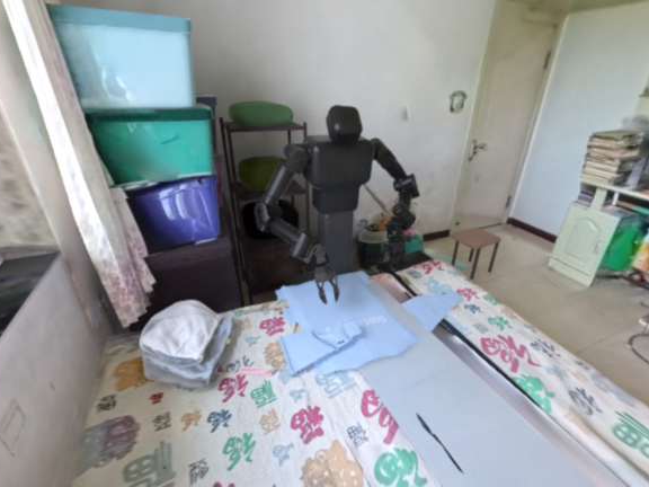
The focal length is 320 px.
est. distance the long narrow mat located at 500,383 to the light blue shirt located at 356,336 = 0.58 m.
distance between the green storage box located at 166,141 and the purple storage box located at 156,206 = 0.27 m.
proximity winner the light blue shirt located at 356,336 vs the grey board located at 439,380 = The grey board.
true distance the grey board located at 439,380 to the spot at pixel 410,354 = 0.15 m.
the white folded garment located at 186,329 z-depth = 1.29 m.
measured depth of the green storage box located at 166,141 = 1.28 m.
